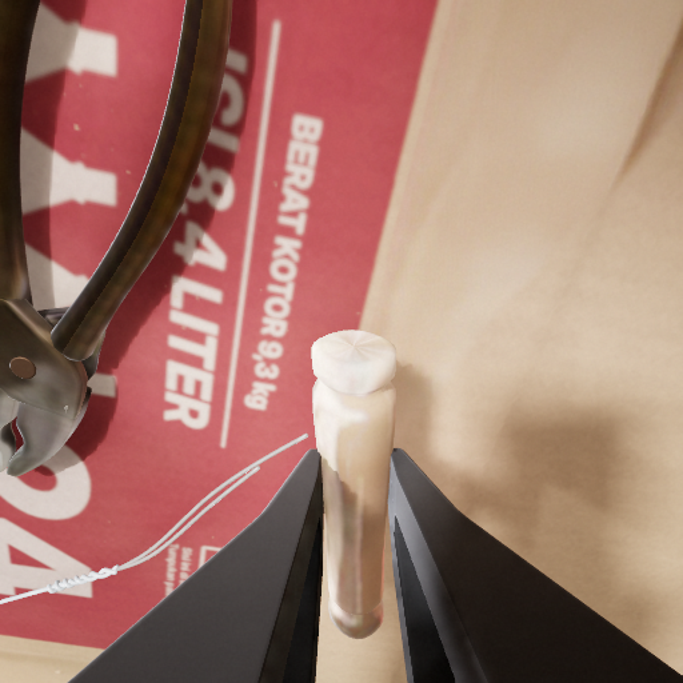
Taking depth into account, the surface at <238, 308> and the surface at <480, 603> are 9.4 centimeters apart.
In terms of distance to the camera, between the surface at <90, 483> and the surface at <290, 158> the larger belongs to the surface at <90, 483>.
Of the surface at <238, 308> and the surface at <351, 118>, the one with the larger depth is the surface at <238, 308>.
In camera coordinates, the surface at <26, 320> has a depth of 12.1 centimeters.
